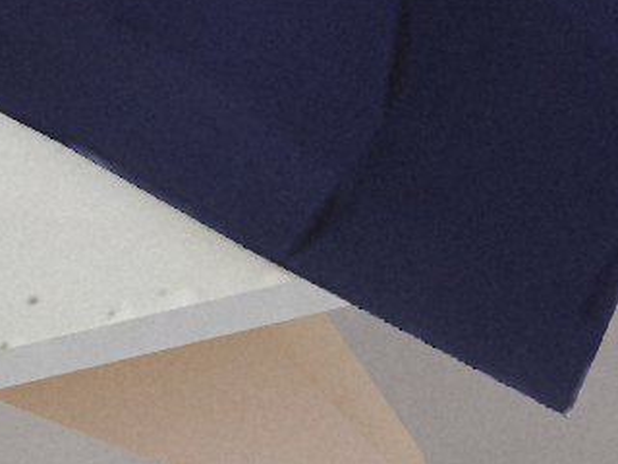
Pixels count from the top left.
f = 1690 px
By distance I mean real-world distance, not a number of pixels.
distance from the point at (182, 312) to the point at (246, 304)? Round it.
=> Approx. 1 centimetre
Estimate, in the real 3D scene, the distance from the point at (149, 35) to the point at (134, 240). Round it.
=> Approx. 3 centimetres
Quick one: depth of the point at (182, 312)? Round it.
=> Approx. 27 centimetres
Say the depth of the point at (134, 240). Round it.
=> Approx. 27 centimetres
What's the z-distance of the point at (609, 190) from the camera? Round it.
=> Approx. 26 centimetres
Guess how far the point at (149, 35) is from the lens. Round it.
=> Approx. 28 centimetres
Quick one: depth of the point at (246, 304)? Round it.
=> Approx. 28 centimetres
Tell me the distance from the viewpoint to the point at (31, 161). Round it.
=> Approx. 28 centimetres
